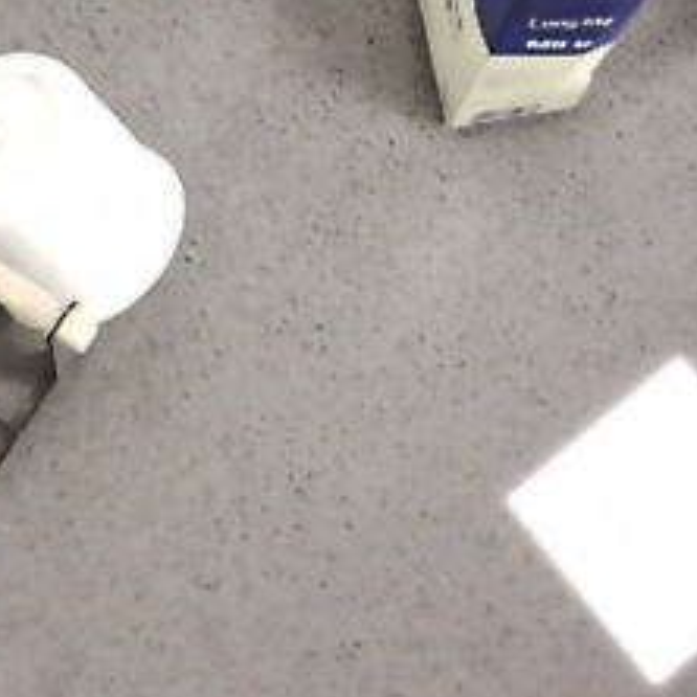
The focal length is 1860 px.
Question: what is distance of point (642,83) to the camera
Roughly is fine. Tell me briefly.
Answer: Depth: 96 cm.

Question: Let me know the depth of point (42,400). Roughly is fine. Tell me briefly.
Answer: Roughly 88 cm from the viewpoint.

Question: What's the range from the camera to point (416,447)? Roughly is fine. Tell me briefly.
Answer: I'd say 92 cm.

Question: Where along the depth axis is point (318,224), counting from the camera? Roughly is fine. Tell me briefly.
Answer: Close to 92 cm.

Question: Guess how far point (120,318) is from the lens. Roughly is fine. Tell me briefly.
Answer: Around 90 cm.

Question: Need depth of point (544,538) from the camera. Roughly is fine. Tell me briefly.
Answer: Roughly 92 cm from the viewpoint.

